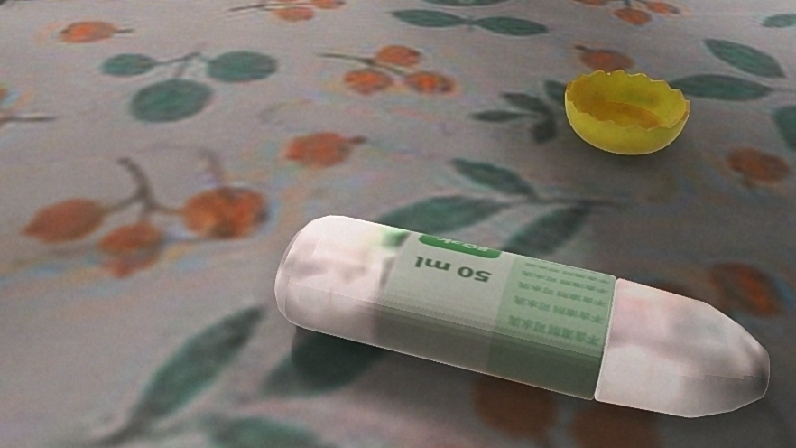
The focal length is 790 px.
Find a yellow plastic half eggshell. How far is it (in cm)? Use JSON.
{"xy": [643, 111], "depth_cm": 32.4}
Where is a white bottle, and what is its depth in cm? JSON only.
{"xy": [526, 336], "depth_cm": 18.9}
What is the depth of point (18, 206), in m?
0.258
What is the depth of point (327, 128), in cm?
31.1
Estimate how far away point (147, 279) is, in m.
0.233
